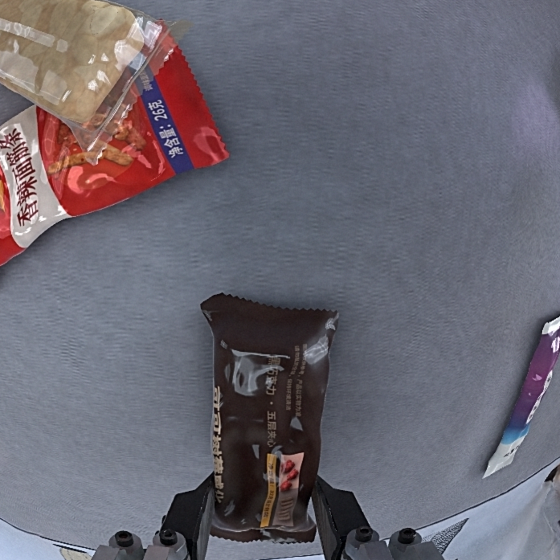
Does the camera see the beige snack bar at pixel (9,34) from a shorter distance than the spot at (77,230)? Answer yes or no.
Yes.
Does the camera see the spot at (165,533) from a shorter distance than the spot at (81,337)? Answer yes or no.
Yes.
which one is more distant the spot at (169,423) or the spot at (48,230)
Between the spot at (48,230) and the spot at (169,423), the one that lies farther from the camera is the spot at (169,423).
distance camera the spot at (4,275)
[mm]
The spot at (4,275) is at a depth of 99 millimeters.
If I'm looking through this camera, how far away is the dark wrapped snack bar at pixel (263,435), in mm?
Judging by eye, the dark wrapped snack bar at pixel (263,435) is 107 millimeters from the camera.
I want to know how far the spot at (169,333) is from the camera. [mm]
The camera sees the spot at (169,333) at a depth of 119 millimeters.
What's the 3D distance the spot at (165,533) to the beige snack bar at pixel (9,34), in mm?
The real-world distance between the spot at (165,533) and the beige snack bar at pixel (9,34) is approximately 165 millimeters.
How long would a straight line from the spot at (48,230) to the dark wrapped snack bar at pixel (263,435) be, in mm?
The distance of the spot at (48,230) from the dark wrapped snack bar at pixel (263,435) is about 115 millimeters.
